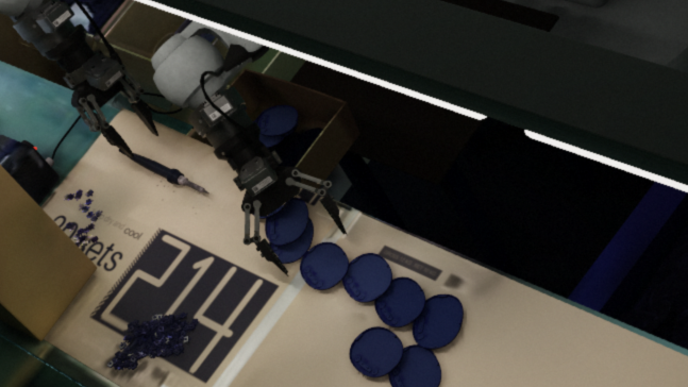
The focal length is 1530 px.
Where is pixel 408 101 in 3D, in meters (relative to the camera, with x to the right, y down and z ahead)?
(0.109, -0.155, 2.577)

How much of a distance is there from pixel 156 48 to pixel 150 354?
148.7 centimetres

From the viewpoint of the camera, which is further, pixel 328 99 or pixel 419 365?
pixel 328 99

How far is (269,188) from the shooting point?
2017mm

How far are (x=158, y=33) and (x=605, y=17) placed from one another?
3.741ft

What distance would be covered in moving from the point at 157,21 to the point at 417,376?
176.1 cm

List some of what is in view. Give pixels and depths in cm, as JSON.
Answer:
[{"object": "brown upright cardboard box", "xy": [5, 261], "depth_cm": 208.2}]

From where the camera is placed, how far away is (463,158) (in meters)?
3.062

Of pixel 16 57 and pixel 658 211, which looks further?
pixel 16 57

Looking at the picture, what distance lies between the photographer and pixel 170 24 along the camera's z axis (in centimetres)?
348.7

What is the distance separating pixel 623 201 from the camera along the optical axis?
284.7cm

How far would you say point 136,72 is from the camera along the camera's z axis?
10.678 feet

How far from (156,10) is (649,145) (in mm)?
2479

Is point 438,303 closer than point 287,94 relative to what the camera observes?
Yes

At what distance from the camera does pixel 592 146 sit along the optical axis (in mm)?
1117

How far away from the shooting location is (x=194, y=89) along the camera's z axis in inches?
78.56

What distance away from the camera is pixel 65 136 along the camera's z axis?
2419mm

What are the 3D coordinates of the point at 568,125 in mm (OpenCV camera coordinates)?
(163, -49, 1116)
